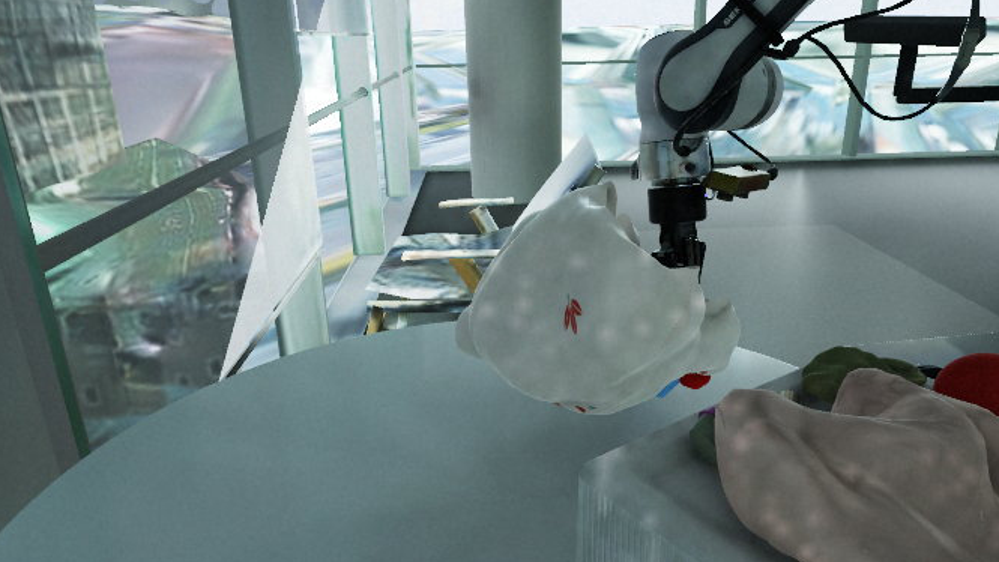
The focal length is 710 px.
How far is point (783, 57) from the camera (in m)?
0.70
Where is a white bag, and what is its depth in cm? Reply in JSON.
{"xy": [571, 298], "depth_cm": 71.3}
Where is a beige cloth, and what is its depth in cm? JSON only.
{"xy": [978, 514], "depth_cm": 39.4}
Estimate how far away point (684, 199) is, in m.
0.90
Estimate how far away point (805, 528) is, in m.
0.39
